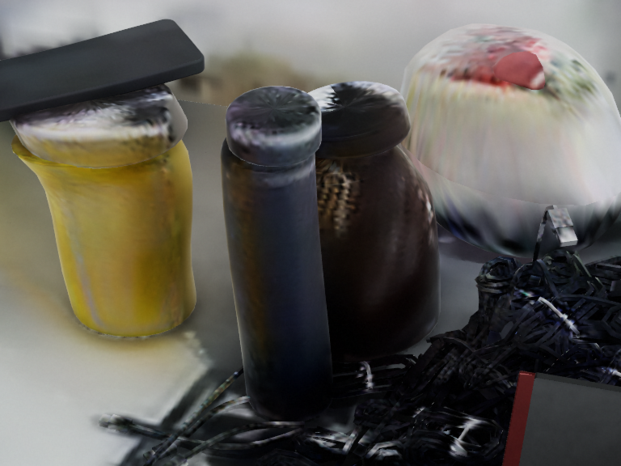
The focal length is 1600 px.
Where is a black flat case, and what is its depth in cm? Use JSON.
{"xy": [161, 50], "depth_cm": 110.5}
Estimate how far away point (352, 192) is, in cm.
104.4
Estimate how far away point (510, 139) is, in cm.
110.8
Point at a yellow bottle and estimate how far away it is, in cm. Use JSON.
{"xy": [124, 216], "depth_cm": 108.1}
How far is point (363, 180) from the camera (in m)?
1.046
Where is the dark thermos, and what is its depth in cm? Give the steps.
Position in the image: (280, 301)
Opposite edges: (232, 281), (323, 274)
Apparent size = sqrt((323 - 232)^2 + (281 - 274)^2) = 91 px
True size: about 5.8 cm
Distance = focal length * true size / apparent size = 1600 * 5.8 / 91 = 102.0 cm
